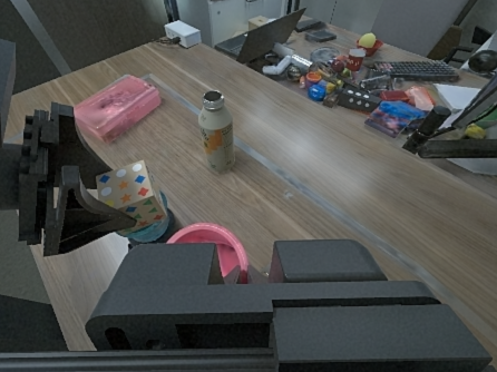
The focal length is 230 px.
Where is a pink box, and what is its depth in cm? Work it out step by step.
Location: (115, 115)
Endpoints: (82, 130), (154, 85)
Size in the image = √((154 − 82)² + (130 − 85)²) = 85 px
True size ≈ 21.9 cm
Depth = focal length × true size ÷ size in the image = 230 × 21.9 ÷ 85 = 59.3 cm
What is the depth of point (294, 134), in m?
0.594
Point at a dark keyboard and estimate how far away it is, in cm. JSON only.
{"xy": [400, 71], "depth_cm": 93.6}
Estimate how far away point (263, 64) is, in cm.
104.2
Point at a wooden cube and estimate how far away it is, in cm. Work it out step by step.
Location: (143, 193)
Endpoints: (118, 168), (142, 228)
Size in the image = √((142 − 118)² + (228 − 168)²) = 65 px
True size ≈ 7.8 cm
Depth = focal length × true size ÷ size in the image = 230 × 7.8 ÷ 65 = 27.6 cm
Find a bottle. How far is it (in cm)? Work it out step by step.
Location: (215, 139)
Endpoints: (200, 131), (232, 129)
Size in the image = √((232 − 200)² + (131 − 129)²) = 32 px
True size ≈ 6.1 cm
Depth = focal length × true size ÷ size in the image = 230 × 6.1 ÷ 32 = 43.8 cm
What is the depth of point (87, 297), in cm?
38.3
